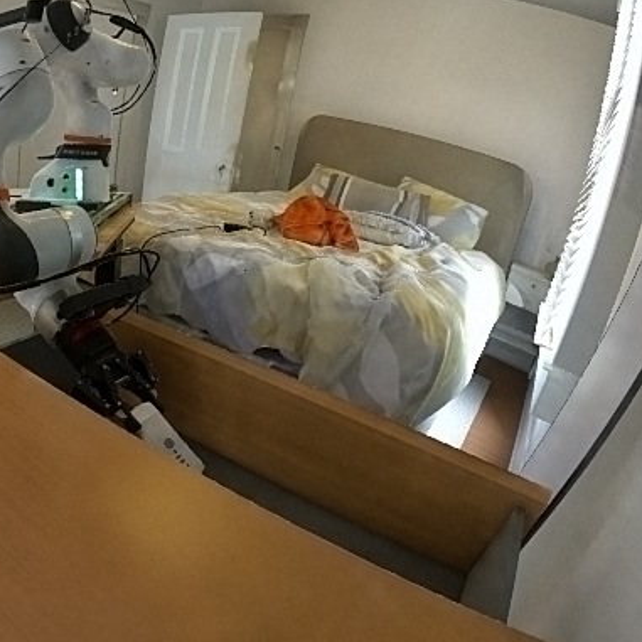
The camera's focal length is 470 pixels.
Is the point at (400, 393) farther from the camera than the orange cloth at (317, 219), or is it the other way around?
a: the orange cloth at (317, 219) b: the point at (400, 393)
a
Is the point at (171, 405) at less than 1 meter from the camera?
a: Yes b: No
a
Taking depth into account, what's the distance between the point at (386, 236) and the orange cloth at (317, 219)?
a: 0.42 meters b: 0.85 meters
a
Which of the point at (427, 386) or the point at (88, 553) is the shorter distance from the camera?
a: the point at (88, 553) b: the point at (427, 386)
a
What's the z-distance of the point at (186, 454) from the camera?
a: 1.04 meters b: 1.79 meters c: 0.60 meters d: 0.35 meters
c
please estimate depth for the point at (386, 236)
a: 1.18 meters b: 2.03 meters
b
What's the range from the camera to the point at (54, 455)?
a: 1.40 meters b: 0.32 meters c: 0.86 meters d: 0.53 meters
b
